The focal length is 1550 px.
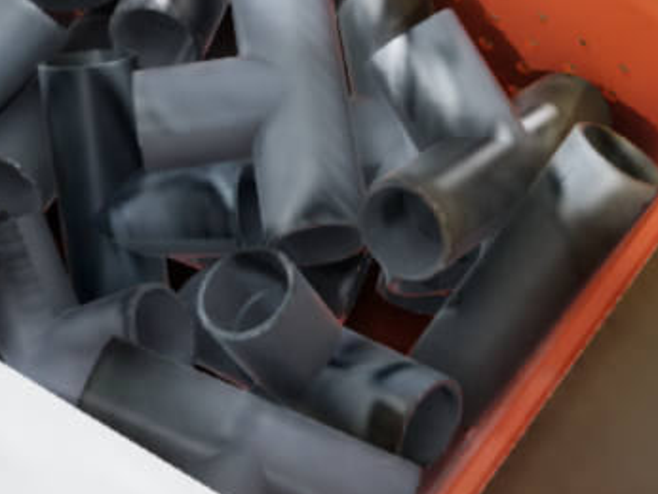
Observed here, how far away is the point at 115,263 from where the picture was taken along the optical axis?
38.0 centimetres

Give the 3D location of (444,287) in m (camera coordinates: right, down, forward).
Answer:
(0.029, 0.010, 0.390)

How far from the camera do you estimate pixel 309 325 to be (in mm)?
353

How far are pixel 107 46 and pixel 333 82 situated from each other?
72 mm

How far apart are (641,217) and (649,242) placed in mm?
14

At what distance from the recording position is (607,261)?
35.3 centimetres

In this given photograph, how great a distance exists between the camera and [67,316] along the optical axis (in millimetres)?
370

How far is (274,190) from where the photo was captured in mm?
353

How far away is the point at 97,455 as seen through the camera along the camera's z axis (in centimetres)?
19.0

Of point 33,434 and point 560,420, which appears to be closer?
point 33,434

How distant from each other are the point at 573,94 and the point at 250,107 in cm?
8.2

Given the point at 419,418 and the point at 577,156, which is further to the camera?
the point at 419,418

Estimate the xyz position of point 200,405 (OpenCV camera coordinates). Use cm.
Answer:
(-2.8, 3.5, 33.7)

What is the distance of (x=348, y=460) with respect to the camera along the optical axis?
33.9cm

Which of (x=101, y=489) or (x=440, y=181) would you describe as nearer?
(x=101, y=489)

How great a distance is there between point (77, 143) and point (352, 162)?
6.8 centimetres

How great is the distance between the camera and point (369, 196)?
34.6 centimetres

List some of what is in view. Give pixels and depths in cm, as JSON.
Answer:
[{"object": "tee", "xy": [426, 94], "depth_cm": 35.9}]
